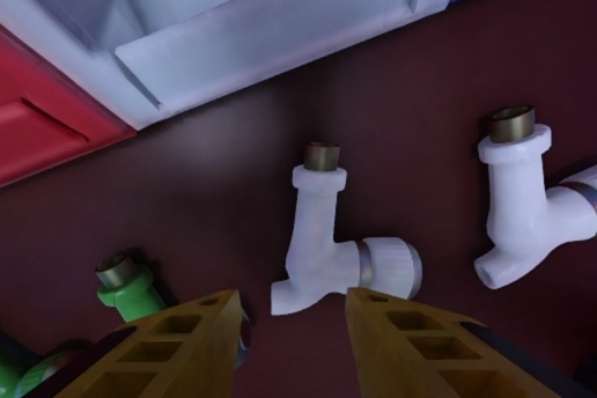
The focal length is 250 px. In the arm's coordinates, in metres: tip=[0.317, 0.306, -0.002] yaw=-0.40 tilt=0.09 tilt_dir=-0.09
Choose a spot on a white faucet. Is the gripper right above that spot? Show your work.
White faucet: at (356, 259)
Going straight down, the gripper lands at: (281, 223)
Gap right in the picture ≈ 0.039 m
Gap up in the picture ≈ -0.011 m
Picture right, in the arm's axes = (cos(yaw), sin(yaw)) = (cos(-0.40), sin(-0.40)) = (0.921, -0.389)
Picture up, in the arm's axes = (-sin(yaw), cos(yaw)) = (0.389, 0.921)
Move = gap right × picture right + gap up × picture up = 0.039 × (0.921, -0.389) + (-0.011) × (0.389, 0.921) = (0.032, -0.025) m
New position = tip + move = (0.317, 0.306) + (0.032, -0.025) = (0.349, 0.281) m
Distance to move = √(0.032² + (-0.025)²) = 0.041 m
Lined up (within 0.02 m)? 0.041 ≥ 0.02, so no
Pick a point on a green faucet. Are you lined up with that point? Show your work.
Green faucet: at (131, 281)
Going straight down, the gripper lands at: (281, 223)
Gap right in the picture ≈ -0.088 m
Gap up in the picture ≈ -0.019 m
Picture right, in the arm's axes = (cos(yaw), sin(yaw)) = (cos(-0.40), sin(-0.40)) = (0.921, -0.389)
Picture up, in the arm's axes = (-sin(yaw), cos(yaw)) = (0.389, 0.921)
Move = gap right × picture right + gap up × picture up = -0.088 × (0.921, -0.389) + (-0.019) × (0.389, 0.921) = (-0.088, 0.017) m
New position = tip + move = (0.317, 0.306) + (-0.088, 0.017) = (0.229, 0.323) m
Distance to move = √((-0.088)² + 0.017²) = 0.090 m
Lined up (within 0.02 m)? 0.090 ≥ 0.02, so no
